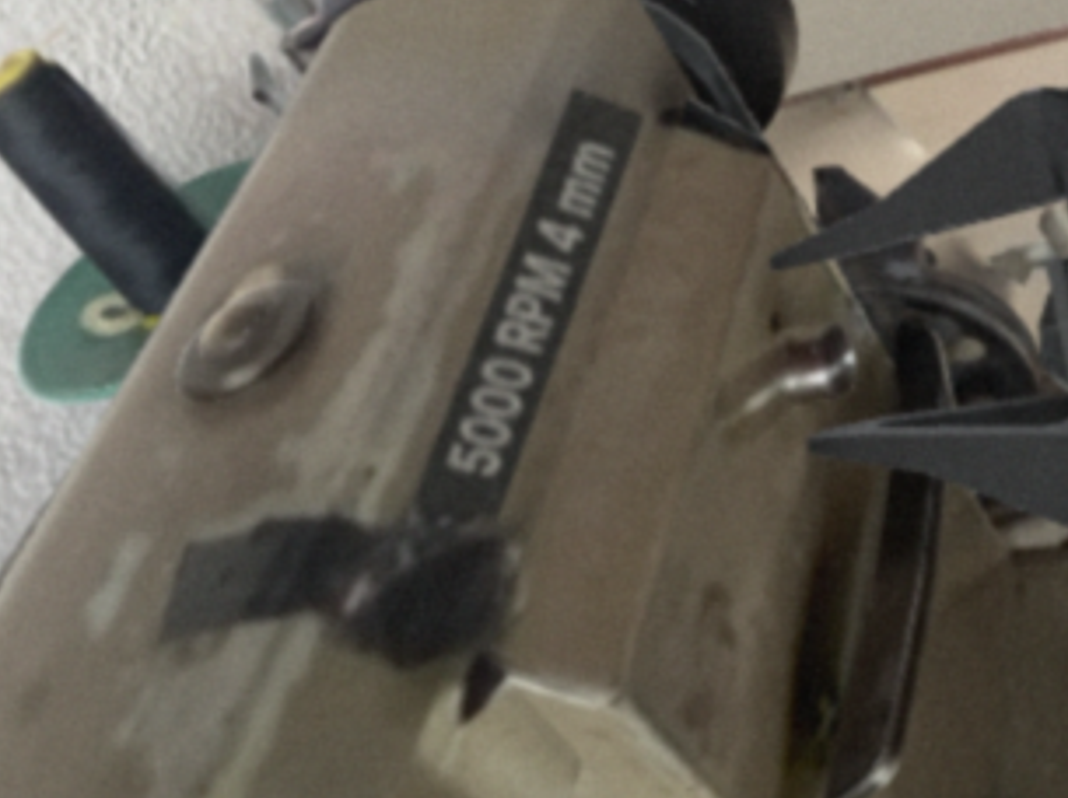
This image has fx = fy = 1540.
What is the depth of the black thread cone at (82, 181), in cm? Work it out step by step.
Physical span ≈ 4.1 cm
Edges: (49, 213), (132, 136)
Span in pixels = sqrt((132 - 49)^2 + (213 - 136)^2) = 113 px
Distance = focal length * physical span / span in pixels = 1540 * 4.1 / 113 = 55.9 cm
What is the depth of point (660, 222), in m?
0.330
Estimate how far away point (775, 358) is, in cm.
33.9
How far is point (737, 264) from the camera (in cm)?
33.3
